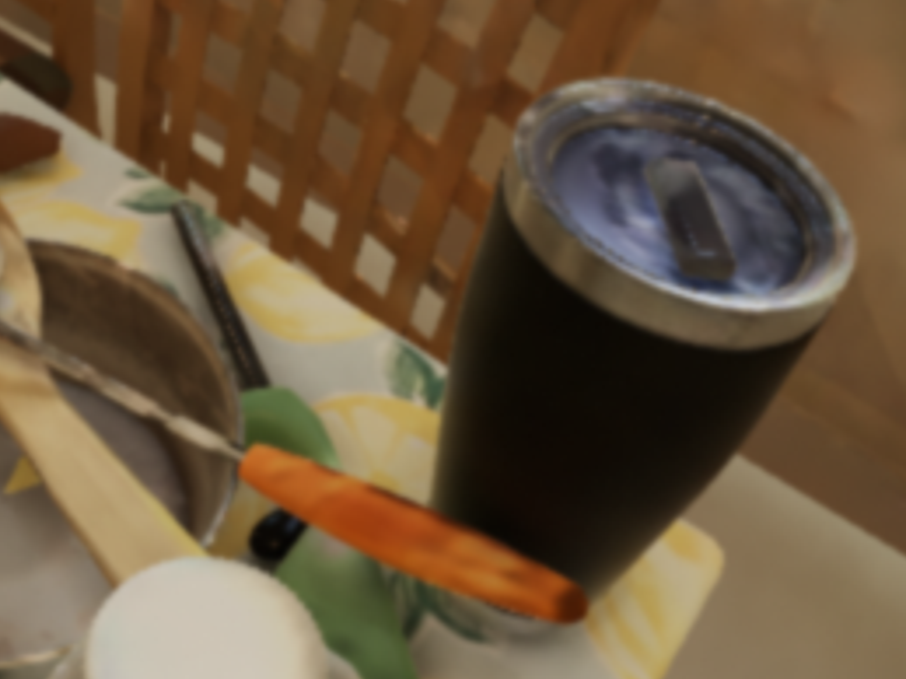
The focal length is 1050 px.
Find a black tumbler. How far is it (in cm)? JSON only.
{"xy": [641, 337], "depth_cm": 22.3}
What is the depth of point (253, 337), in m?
0.40
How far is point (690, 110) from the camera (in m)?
0.28
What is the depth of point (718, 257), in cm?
23.2
